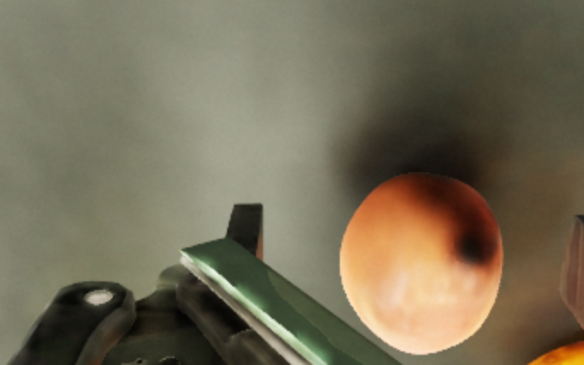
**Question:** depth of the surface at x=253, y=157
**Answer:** 18.8 cm

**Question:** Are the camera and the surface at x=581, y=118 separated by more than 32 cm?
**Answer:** No

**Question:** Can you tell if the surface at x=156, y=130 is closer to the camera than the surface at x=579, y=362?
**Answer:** Yes

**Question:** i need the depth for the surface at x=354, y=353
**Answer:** 8.8 cm

